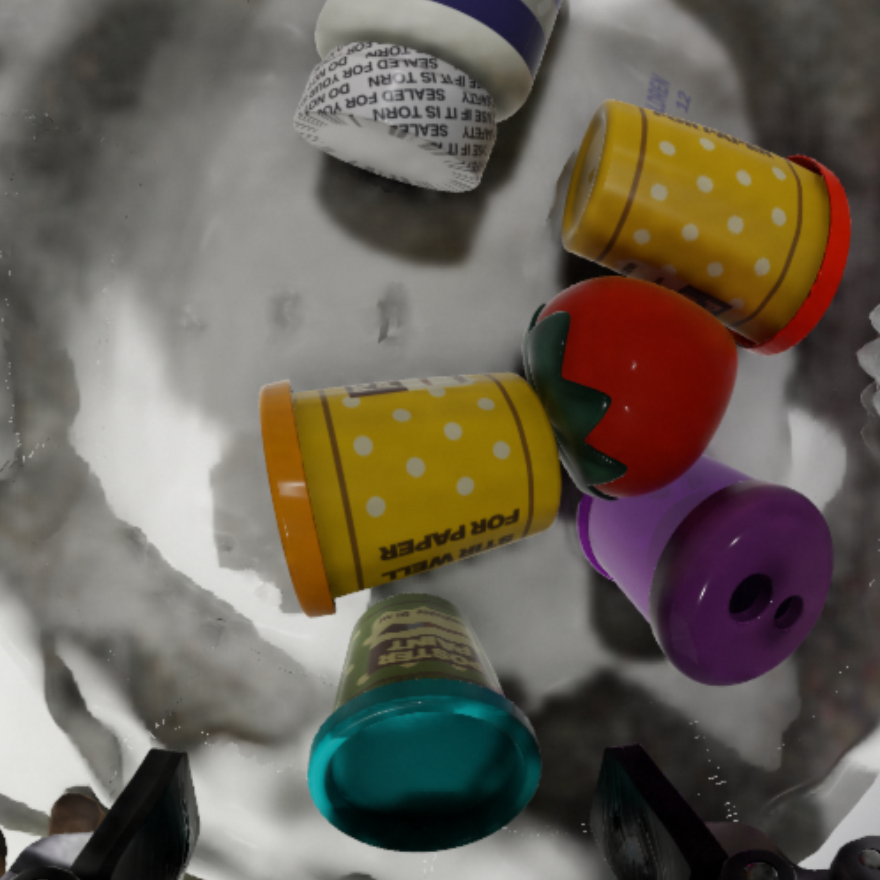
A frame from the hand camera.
### How far up or down in the gripper frame must the TCP shift to be aligned with point (863, 451) (millimetres)? Answer in a sentence.
In the tool frame, the up-or-down offset from the tool line to point (863, 451) is 67 mm up.

### Say the move that gets the fingers lined up with point (492, 744). I need it in millimetres. Answer in a sentence.
The in-plane displacement between the gripper axis and point (492, 744) amounts to 21 mm right and 1 mm up.

### Is point (743, 32) inside 300 mm of the manipulator's finger tips? Yes or no?
Yes

### What's the depth to point (492, 744) (millimetres)? Answer in a sentence.
The estimated depth of point (492, 744) from the camera is 111 mm.

### To grab point (863, 451), do I steer left or right? Answer in a sentence.
To line up with point (863, 451), the gripper must shift right.

### How far does the hand need to go straight ahead to be even with point (863, 451) (millimetres)? Answer in a sentence.
Counting only the direction the gripper points, point (863, 451) is ahead of the jaw tips by 13 mm.

